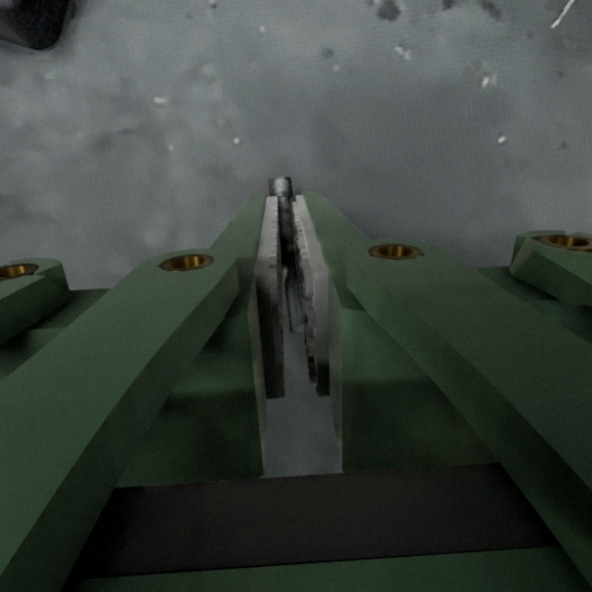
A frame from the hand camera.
The z-distance from the camera to the spot at (x=122, y=3) is 142 mm.
Of the spot at (x=38, y=591) and the spot at (x=436, y=99), the one with the larger depth is the spot at (x=436, y=99).
Looking through the camera, the spot at (x=201, y=161) is about 145 mm away.
Between the spot at (x=500, y=467) and the spot at (x=21, y=83), the lens is nearest to the spot at (x=500, y=467).
The spot at (x=451, y=231) is at a depth of 146 mm.
